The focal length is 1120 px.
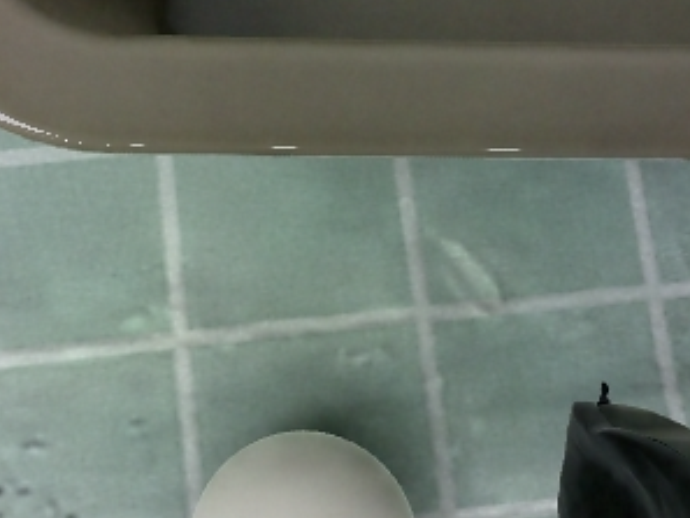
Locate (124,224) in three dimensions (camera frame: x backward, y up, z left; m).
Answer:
(-0.222, 0.007, 0.044)

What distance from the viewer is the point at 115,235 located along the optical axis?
22.2cm

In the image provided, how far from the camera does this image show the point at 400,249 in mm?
227

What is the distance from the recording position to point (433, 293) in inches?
8.89

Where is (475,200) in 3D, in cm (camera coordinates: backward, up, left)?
(-23.0, 1.2, -2.6)

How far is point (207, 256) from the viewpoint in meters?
0.223

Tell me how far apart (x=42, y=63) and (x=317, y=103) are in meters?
0.034

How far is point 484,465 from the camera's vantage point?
0.729ft

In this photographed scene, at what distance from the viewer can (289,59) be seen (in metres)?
0.138

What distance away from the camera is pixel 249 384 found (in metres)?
0.221

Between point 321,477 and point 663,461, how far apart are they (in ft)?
0.397

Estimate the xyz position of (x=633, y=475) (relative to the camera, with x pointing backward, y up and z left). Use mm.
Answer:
(-75, -14, -19)

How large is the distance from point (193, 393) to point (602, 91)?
0.110m

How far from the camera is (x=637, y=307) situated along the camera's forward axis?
0.231 meters

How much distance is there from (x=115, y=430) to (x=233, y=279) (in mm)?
37

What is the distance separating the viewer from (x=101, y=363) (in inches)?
8.54

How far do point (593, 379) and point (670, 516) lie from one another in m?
0.161

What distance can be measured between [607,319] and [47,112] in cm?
13.4
